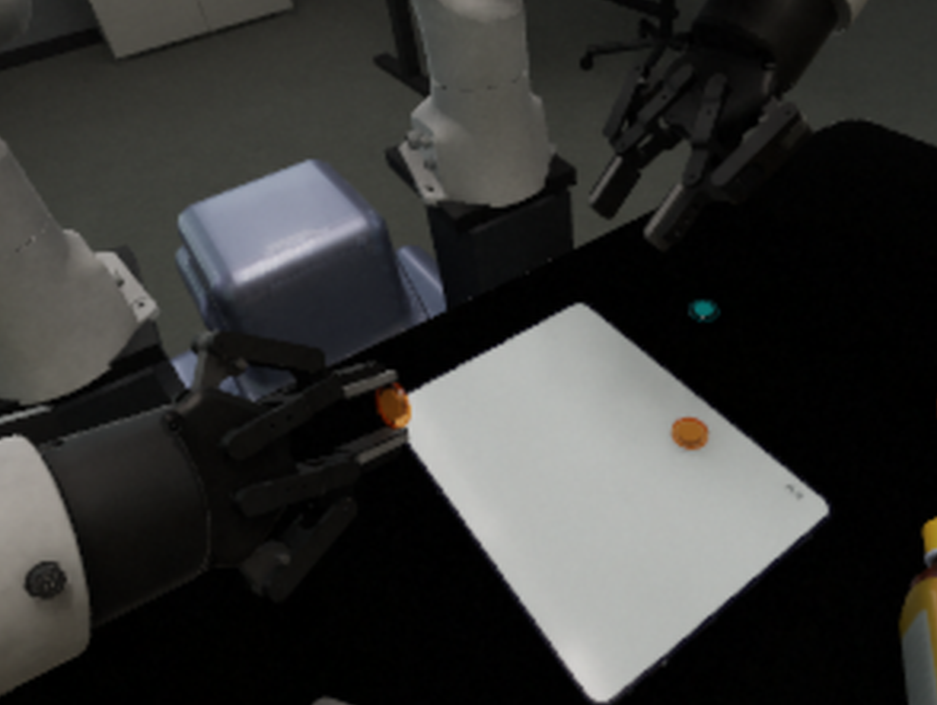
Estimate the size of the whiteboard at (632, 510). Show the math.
Physical size ~ 29.2 cm
Opposite edges: (497, 344), (718, 615)
Size in pixels = sqrt((718 - 497)**2 + (615 - 344)**2) = 350 px
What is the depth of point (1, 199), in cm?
56.1
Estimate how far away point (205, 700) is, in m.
0.444
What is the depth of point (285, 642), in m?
0.467
